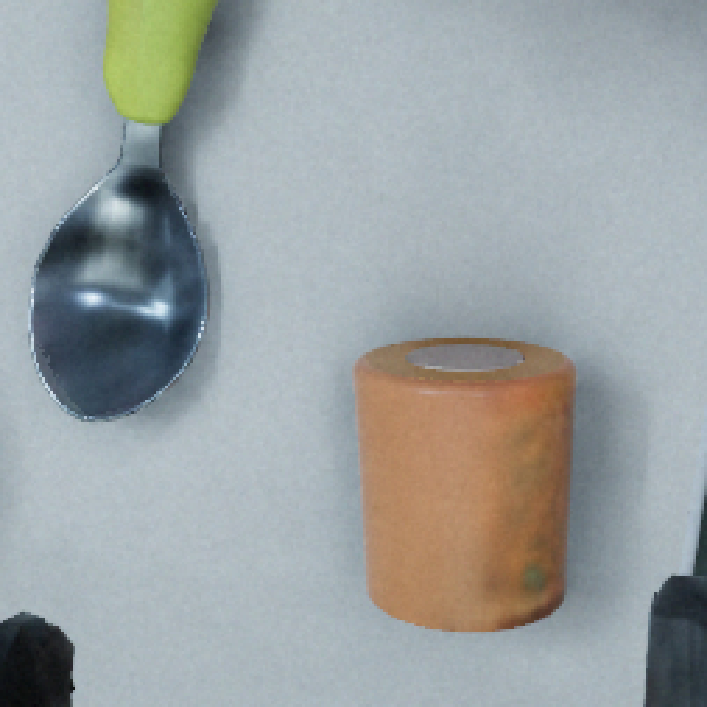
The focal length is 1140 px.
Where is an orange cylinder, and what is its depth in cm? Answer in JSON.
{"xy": [482, 482], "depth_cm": 16.9}
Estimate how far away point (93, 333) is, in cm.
21.0
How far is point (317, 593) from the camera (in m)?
0.210
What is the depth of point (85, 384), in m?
0.205
